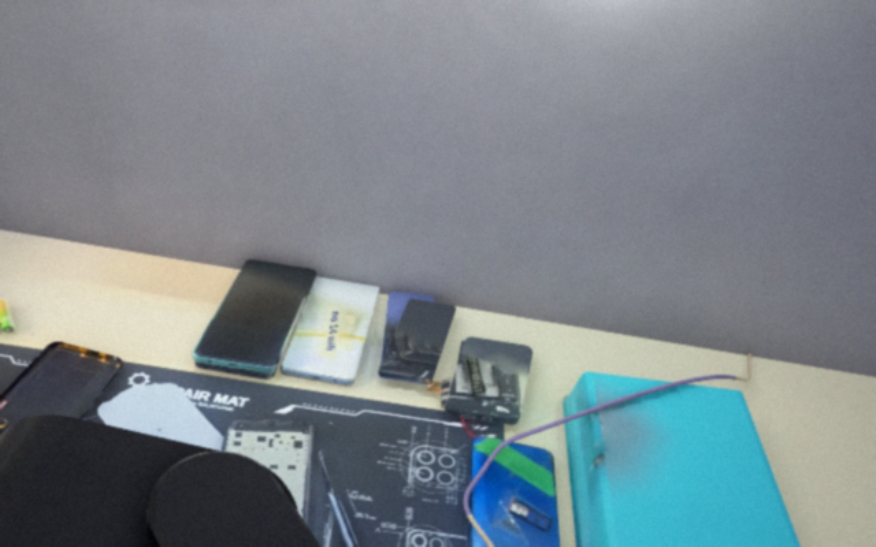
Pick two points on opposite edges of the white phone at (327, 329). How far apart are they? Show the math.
Actual size ≈ 7.3 cm
Edges: (298, 322), (365, 340)
Size in pixels = sqrt((365 - 298)^2 + (340 - 322)^2) = 69 px
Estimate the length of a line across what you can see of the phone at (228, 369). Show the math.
Actual size ≈ 7.4 cm
Edges: (197, 366), (275, 375)
Size in pixels = sqrt((275 - 197)^2 + (375 - 366)^2) = 79 px
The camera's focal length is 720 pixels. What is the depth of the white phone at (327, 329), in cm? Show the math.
Depth = focal length * actual size / size in pixels = 720 * 7.3 / 69 = 76.2 cm
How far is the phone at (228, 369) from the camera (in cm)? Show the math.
Depth = focal length * actual size / size in pixels = 720 * 7.4 / 79 = 67.4 cm
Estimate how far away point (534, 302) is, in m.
0.82
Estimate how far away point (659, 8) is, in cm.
62.6
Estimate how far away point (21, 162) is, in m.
0.77
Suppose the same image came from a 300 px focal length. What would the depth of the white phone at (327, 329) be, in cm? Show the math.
Depth = focal length * actual size / size in pixels = 300 * 7.3 / 69 = 31.7 cm
